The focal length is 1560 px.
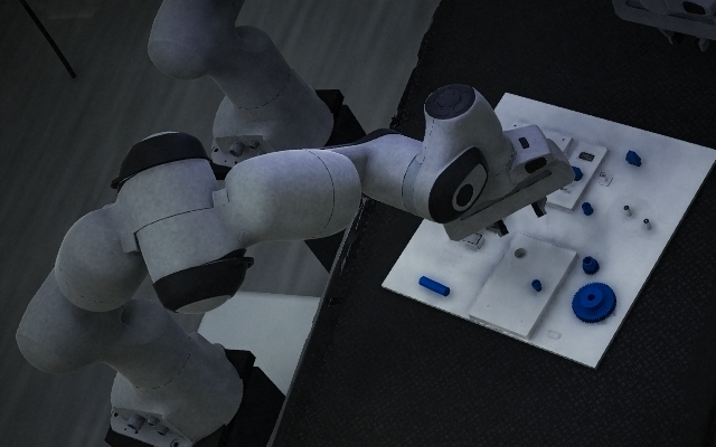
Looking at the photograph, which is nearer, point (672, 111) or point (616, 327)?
point (616, 327)

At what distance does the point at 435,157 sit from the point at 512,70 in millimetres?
523

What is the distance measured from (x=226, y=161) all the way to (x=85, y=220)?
0.784 metres

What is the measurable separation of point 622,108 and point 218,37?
0.624m

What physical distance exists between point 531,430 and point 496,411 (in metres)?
0.064

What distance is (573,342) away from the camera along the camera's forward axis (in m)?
2.179

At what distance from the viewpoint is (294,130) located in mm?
2525

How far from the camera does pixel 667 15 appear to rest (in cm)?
220.9

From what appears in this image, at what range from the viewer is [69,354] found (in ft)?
6.757

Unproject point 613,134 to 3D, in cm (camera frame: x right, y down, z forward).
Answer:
(38.6, -13.4, 235.4)

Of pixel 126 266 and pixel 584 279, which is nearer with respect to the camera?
pixel 126 266

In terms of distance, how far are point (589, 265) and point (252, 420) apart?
0.568m

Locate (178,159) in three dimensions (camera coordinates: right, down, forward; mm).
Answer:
(-209, -75, 1816)

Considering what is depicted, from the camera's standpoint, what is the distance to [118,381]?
235.3 centimetres

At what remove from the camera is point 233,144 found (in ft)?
8.425

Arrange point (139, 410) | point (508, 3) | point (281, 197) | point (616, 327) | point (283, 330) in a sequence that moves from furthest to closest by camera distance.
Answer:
point (283, 330)
point (508, 3)
point (139, 410)
point (616, 327)
point (281, 197)

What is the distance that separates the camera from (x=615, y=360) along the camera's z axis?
2.146 m

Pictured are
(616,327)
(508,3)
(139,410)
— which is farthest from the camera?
(508,3)

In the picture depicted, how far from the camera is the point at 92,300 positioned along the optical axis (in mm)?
1923

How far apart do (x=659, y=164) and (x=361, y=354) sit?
0.521 metres

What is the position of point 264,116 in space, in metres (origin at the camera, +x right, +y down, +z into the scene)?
(-0.149, -0.171, 2.492)

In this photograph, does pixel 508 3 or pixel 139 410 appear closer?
pixel 139 410

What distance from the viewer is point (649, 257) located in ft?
7.243
